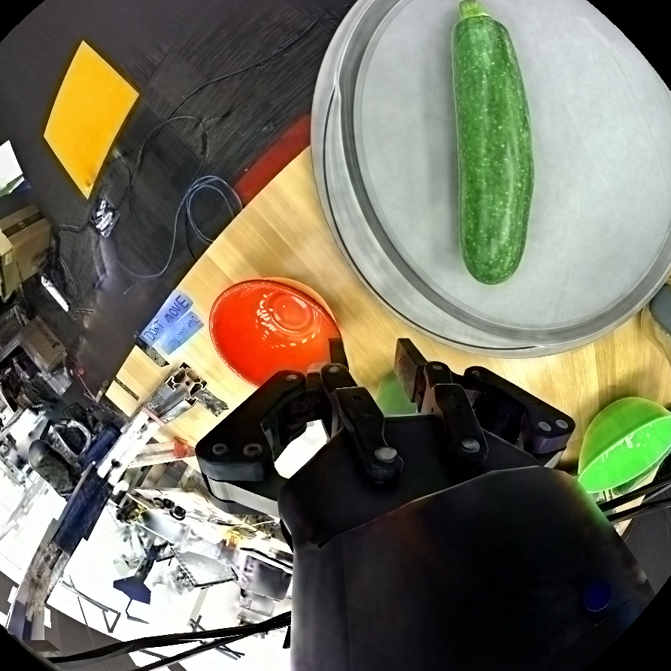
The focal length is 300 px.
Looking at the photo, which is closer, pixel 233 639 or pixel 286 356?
pixel 233 639

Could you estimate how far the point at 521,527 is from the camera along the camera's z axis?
2.9cm

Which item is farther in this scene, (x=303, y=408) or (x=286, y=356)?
(x=286, y=356)

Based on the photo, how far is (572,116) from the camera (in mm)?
117

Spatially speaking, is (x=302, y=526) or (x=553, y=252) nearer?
(x=302, y=526)

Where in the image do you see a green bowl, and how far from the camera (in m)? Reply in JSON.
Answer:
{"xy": [602, 438], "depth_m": 0.218}

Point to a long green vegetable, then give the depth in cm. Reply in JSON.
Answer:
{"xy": [491, 104], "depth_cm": 10.4}

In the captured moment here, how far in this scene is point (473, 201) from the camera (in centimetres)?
14.5

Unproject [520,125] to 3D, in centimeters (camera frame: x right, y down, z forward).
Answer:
(9.9, -10.8, 10.6)

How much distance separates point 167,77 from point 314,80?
57.4 cm

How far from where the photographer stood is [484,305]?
0.22 meters

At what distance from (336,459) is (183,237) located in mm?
1253

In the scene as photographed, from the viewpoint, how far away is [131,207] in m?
1.01

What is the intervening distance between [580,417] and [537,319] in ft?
0.60

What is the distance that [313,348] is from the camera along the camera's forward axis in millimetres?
265

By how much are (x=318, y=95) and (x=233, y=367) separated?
0.22 meters

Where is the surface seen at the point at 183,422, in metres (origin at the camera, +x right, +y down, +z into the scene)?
(-0.253, 0.147, 0.435)

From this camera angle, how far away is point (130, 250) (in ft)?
3.77

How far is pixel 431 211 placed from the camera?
18.6cm
